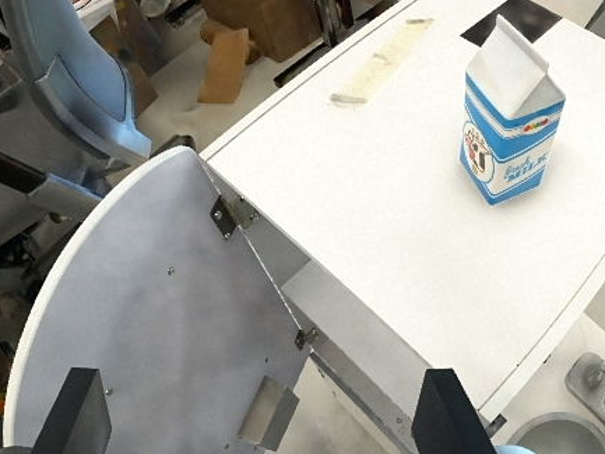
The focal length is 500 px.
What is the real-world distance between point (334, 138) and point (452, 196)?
0.09 metres

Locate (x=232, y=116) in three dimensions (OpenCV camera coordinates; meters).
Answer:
(-0.217, -0.353, 1.545)

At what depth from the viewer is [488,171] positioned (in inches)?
10.27

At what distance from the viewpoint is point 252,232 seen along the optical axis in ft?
1.42

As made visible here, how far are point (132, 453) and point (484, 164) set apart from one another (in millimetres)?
334

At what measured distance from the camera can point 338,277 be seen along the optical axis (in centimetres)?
27.8

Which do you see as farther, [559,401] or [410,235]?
[559,401]

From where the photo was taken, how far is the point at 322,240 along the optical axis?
292 mm

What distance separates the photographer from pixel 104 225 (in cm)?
27.7

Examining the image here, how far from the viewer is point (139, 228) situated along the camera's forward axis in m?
0.31

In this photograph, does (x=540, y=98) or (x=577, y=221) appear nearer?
(x=540, y=98)

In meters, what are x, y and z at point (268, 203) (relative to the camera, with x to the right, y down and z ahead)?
(-0.021, -0.015, 0.314)

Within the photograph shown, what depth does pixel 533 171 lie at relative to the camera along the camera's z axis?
26.1 centimetres

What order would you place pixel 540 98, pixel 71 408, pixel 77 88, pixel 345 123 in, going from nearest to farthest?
pixel 71 408 → pixel 540 98 → pixel 345 123 → pixel 77 88

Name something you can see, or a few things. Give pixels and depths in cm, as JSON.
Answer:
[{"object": "milk carton", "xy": [528, 122], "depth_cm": 22.2}]

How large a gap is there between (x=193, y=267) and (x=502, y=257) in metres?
0.23

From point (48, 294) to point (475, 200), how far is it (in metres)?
0.25

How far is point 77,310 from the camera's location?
27.0cm
